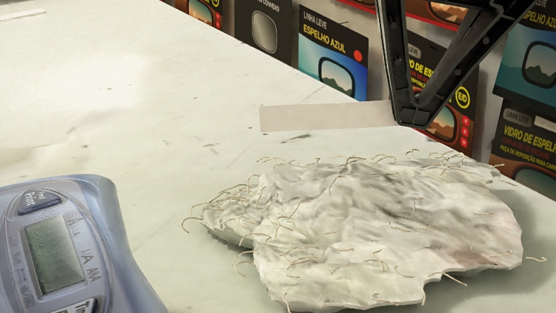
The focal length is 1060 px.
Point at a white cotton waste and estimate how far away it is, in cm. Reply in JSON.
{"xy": [390, 234], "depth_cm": 42.3}
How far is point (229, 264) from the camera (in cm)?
43.5
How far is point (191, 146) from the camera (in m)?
0.547
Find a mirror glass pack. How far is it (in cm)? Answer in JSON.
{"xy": [539, 53], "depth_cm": 161.2}
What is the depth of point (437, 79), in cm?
44.3
